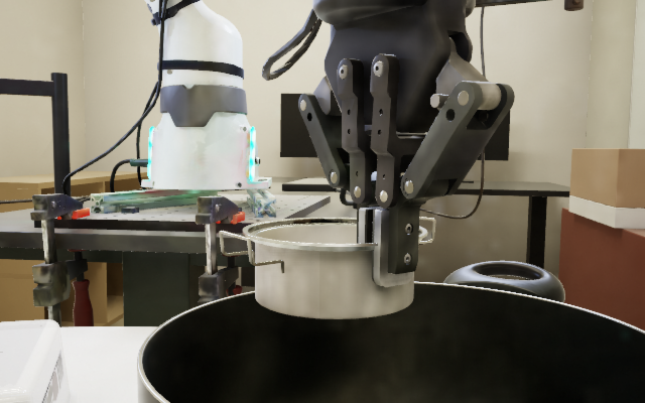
the carton at (608, 183) farther than the short small steel pot at (285, 276) by: 1514 millimetres.
depth to the point at (186, 316): 328 millimetres.
depth of the point at (62, 120): 1026 millimetres.
the point at (411, 169) depth (from camera): 263 millimetres.
nearer item, the point at (237, 273) vs the point at (309, 114): The point at (309, 114).
which farther the point at (195, 279) or the point at (459, 311): The point at (195, 279).
